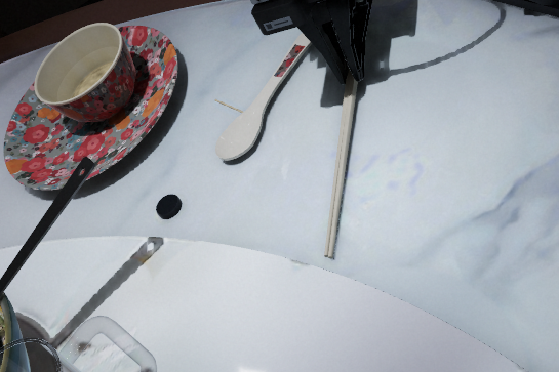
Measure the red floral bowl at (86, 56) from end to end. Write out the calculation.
Actual size ~ 10.2 cm
Endpoints: (40, 100), (130, 55)
Size in the image = sqrt((130 - 40)**2 + (100 - 55)**2) = 101 px
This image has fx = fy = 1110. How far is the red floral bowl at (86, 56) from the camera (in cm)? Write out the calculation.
Depth = focal length * actual size / size in the image = 1110 * 10.2 / 101 = 112.1 cm
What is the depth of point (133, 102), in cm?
112.9
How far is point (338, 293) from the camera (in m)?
0.825
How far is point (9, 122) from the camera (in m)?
1.189
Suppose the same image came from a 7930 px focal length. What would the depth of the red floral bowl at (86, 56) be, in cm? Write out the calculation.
Depth = focal length * actual size / size in the image = 7930 * 10.2 / 101 = 800.9 cm
